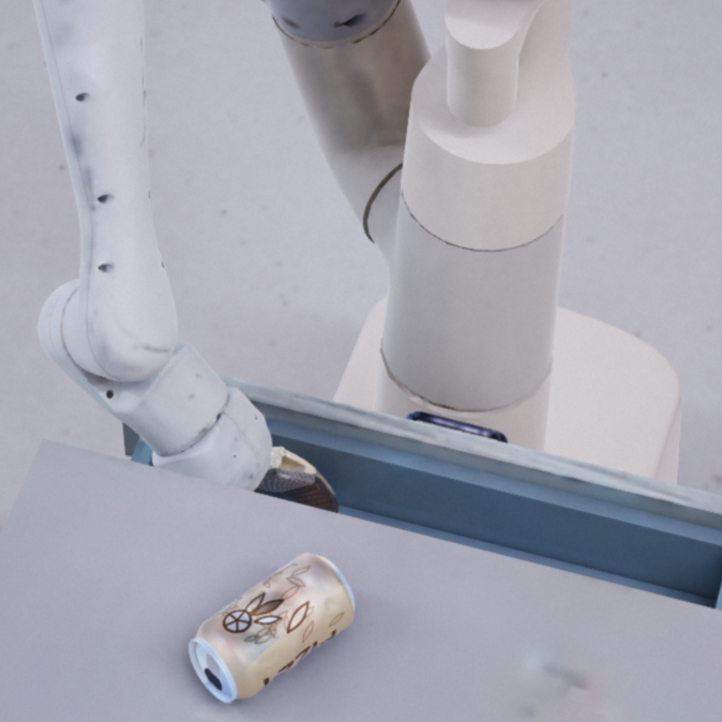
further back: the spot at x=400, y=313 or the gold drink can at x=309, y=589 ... the spot at x=400, y=313
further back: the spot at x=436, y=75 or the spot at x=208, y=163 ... the spot at x=208, y=163
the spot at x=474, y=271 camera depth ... 7.7 feet
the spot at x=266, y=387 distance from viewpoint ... 7.8 feet
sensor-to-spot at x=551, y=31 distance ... 7.3 feet
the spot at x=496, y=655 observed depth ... 6.9 feet
